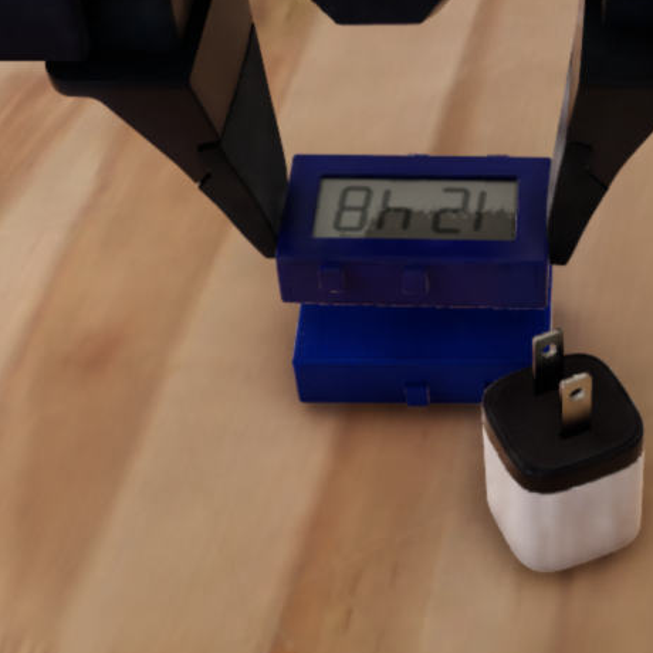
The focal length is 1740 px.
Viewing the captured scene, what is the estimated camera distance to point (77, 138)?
0.481 m

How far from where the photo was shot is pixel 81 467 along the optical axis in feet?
1.313

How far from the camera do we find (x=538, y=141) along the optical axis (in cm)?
45.9

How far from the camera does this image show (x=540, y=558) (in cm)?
36.2

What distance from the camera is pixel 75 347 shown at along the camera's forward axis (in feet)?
1.400

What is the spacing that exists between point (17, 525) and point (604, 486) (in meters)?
0.133

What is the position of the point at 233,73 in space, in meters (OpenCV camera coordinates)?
(-0.019, -0.051, 0.350)

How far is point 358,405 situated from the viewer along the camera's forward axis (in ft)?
1.325

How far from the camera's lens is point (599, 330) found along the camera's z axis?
412 millimetres

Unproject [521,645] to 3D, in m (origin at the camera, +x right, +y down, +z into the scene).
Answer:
(0.040, 0.066, 0.355)

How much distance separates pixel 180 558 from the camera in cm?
37.9

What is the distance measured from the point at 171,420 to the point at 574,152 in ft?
0.405
